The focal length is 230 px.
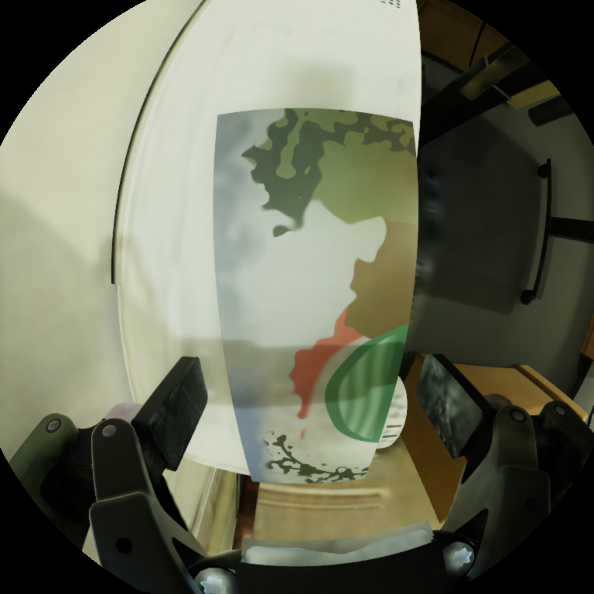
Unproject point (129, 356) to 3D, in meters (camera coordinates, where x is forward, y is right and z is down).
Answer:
(0.094, -0.086, 0.031)

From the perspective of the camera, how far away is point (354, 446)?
10.6 centimetres

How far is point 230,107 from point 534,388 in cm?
134.6

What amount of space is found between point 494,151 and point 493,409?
3.640 ft

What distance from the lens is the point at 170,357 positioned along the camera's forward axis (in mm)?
93

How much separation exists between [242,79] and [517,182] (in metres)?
1.20

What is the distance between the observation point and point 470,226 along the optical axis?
650mm

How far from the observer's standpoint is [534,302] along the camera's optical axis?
0.73 m

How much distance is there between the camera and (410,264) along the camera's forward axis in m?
0.08

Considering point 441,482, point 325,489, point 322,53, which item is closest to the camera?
point 322,53

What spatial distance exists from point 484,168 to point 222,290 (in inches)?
40.77

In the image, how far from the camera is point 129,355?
0.307 feet

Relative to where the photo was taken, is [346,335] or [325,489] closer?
[346,335]

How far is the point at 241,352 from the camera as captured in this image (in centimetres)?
9.0

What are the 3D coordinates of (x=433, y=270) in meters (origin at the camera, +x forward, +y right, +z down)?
(0.697, 0.474, -0.093)

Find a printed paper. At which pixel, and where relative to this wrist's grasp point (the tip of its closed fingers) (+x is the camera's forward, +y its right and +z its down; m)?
(322, 393), offset (0.003, 0.004, 0.015)

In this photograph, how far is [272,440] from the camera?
104 millimetres

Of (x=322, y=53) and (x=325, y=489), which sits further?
(x=325, y=489)
